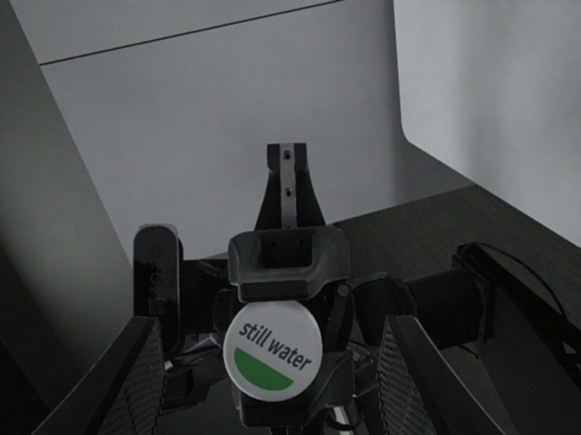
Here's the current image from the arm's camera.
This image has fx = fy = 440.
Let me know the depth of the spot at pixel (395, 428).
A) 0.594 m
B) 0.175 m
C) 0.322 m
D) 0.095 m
D

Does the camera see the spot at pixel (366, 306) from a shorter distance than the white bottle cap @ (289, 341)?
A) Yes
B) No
B

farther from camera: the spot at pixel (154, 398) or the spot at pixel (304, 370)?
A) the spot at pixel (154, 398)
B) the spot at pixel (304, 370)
B

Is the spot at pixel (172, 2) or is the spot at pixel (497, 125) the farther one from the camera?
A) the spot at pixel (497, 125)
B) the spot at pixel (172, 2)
B

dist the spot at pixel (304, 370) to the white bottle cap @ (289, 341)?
0.010 m

